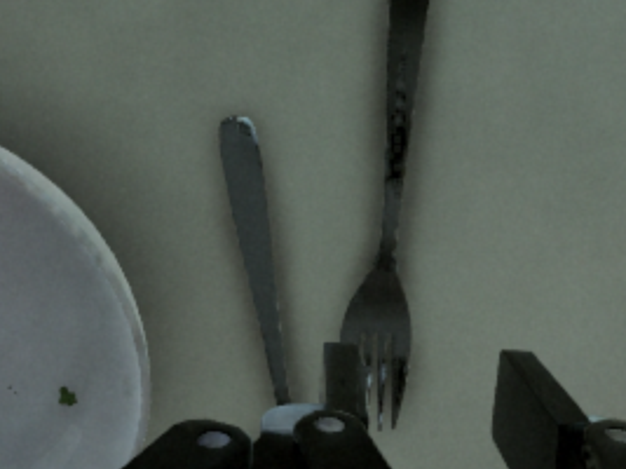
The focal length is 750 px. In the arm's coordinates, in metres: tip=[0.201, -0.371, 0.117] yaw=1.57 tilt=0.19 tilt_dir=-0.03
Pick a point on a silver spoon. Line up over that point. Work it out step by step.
Silver spoon: at (256, 223)
Going straight down, the gripper lands at: (379, 203)
Error right in the image ≈ -0.044 m
Error up in the image ≈ -0.009 m
Image right, in the arm's axes = (cos(yaw), sin(yaw)) = (cos(1.57), sin(1.57)) = (0.001, 1.000)
Image up, in the arm's axes = (-sin(yaw), cos(yaw)) = (-1.000, 0.001)
Move = error right × image right + error up × image up = -0.044 × (0.001, 1.000) + (-0.009) × (-1.000, 0.001) = (0.009, -0.044) m
New position = tip + move = (0.201, -0.371) + (0.009, -0.044) = (0.210, -0.415) m
Distance to move = √(0.009² + (-0.044)²) = 0.045 m
Lined up before moving (within 0.02 m)? 0.045 ≥ 0.02, so no
